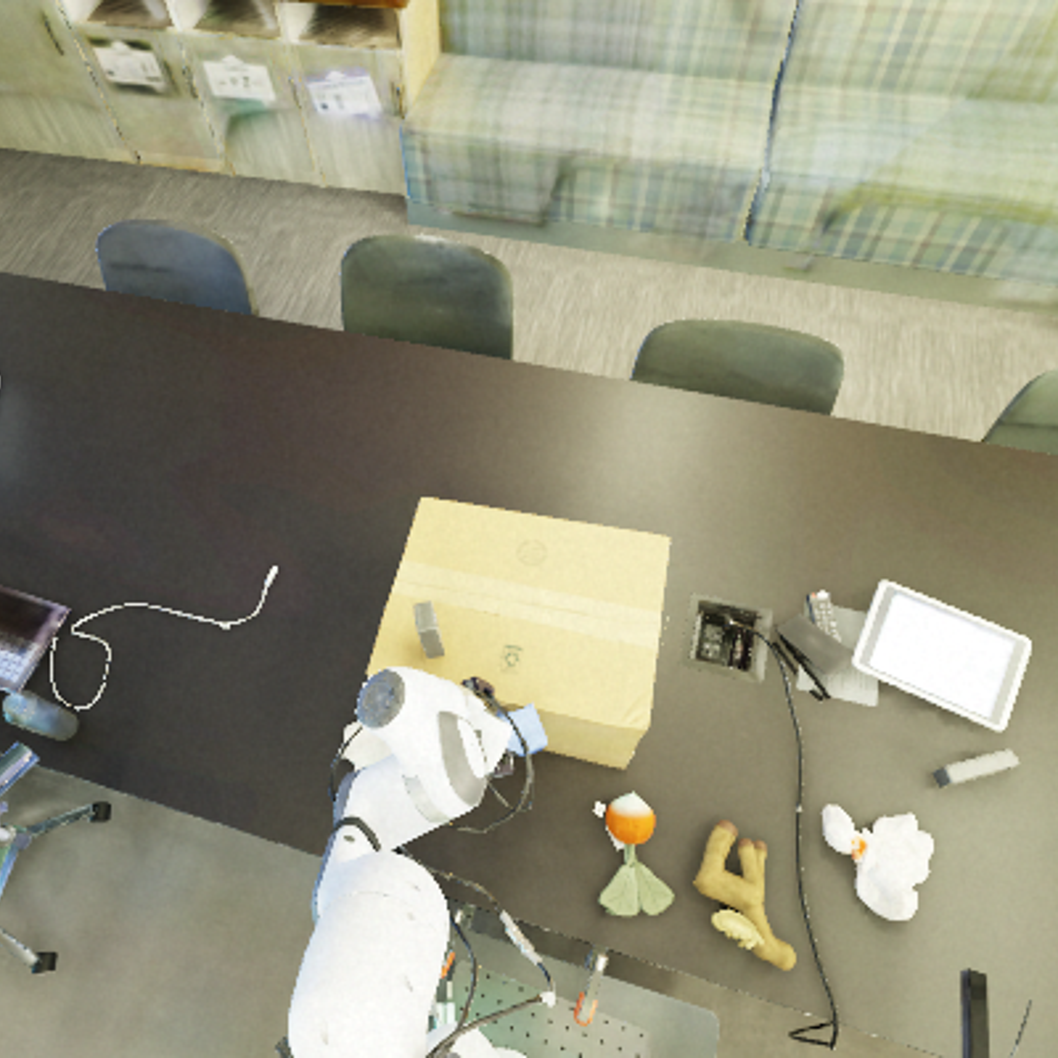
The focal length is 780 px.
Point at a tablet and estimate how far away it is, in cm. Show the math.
Location: (927, 662)
Edge pixels: (924, 698), (960, 611)
Size in the image = √((960 - 924)² + (698 - 611)²) = 94 px
Physical size ≈ 17.9 cm
Distance from the camera = focal length × physical size / size in the image = 780 × 17.9 / 94 = 148.5 cm
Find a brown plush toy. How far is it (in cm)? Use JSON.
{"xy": [752, 890], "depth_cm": 129.8}
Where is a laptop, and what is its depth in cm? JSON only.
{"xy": [14, 644], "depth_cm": 167.2}
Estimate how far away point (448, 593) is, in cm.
137.8
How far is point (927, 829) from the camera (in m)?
1.376
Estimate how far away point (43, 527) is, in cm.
182.6
